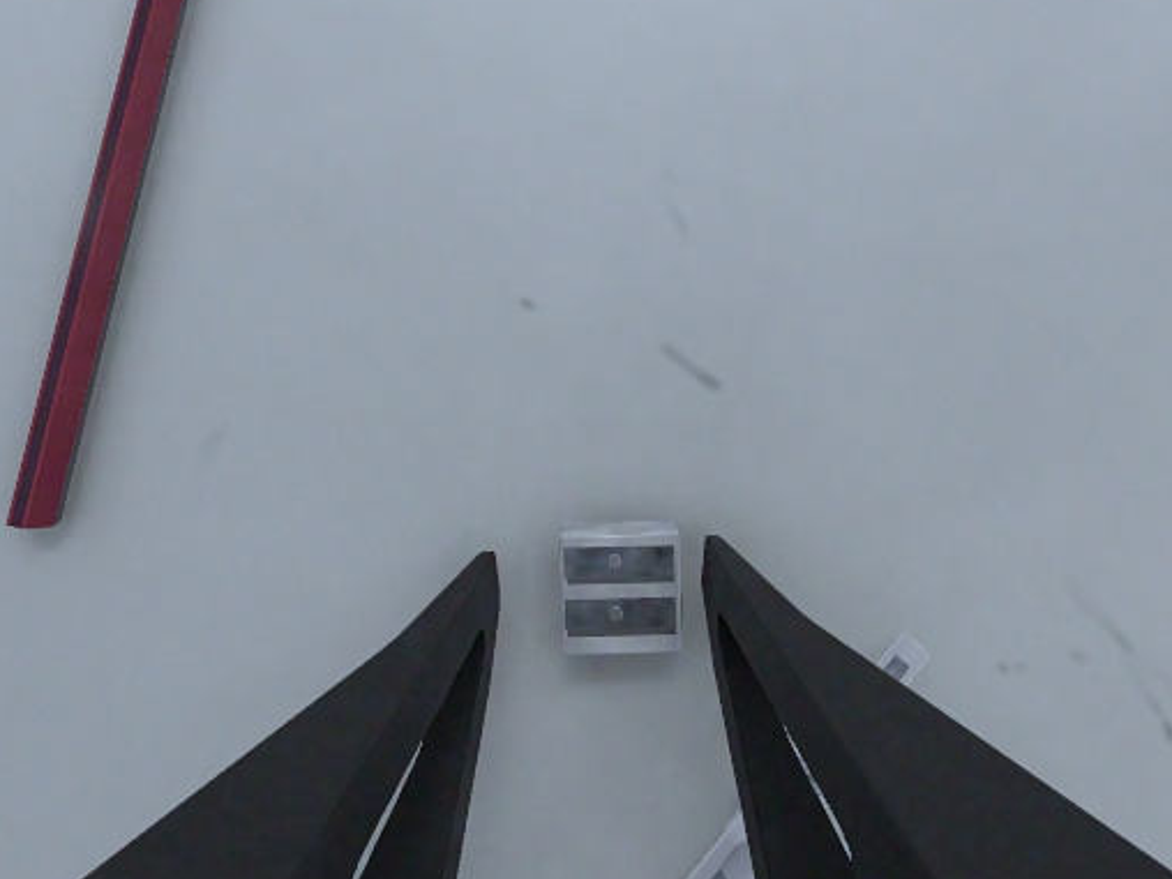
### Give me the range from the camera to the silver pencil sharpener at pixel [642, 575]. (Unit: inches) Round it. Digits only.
4

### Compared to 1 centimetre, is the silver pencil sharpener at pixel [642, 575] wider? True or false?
True.

